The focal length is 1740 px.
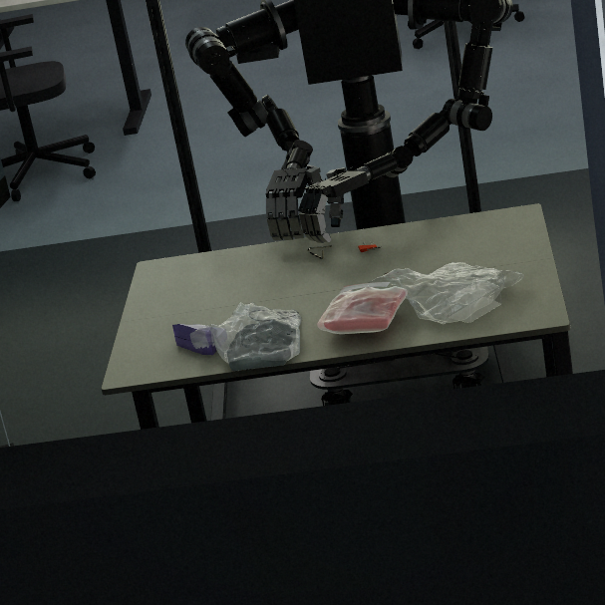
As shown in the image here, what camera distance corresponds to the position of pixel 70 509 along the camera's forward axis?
398.5 centimetres

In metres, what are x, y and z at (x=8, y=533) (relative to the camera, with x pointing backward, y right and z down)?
(-4.019, -0.678, 0.533)

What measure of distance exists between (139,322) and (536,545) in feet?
4.495

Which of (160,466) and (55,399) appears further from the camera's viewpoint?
(55,399)

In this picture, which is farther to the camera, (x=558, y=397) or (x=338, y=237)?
(x=338, y=237)

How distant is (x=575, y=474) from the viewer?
3893 mm

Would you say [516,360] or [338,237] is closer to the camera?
[338,237]

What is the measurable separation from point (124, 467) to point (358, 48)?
5.614ft

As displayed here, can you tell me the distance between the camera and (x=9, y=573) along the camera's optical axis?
13.343 feet

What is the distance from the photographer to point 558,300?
4.477 meters

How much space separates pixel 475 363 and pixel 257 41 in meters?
1.193

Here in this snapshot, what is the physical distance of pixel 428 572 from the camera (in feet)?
13.189

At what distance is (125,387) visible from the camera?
4.450 meters

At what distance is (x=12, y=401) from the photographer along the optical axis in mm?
6227

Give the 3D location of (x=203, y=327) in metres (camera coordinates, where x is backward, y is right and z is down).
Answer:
(-4.535, -0.257, 0.065)

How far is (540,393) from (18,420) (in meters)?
2.557

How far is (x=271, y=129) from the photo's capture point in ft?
17.569

